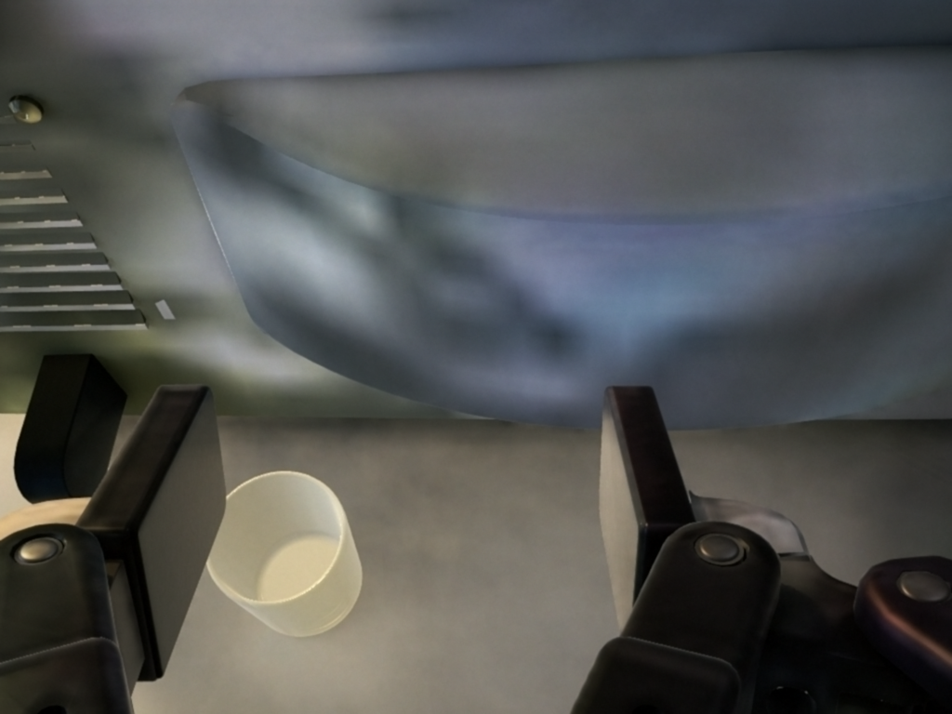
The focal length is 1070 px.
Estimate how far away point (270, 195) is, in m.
0.219
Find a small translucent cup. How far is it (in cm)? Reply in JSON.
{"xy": [307, 569], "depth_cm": 32.4}
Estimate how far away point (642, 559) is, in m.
0.120
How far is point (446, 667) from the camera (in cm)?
30.7
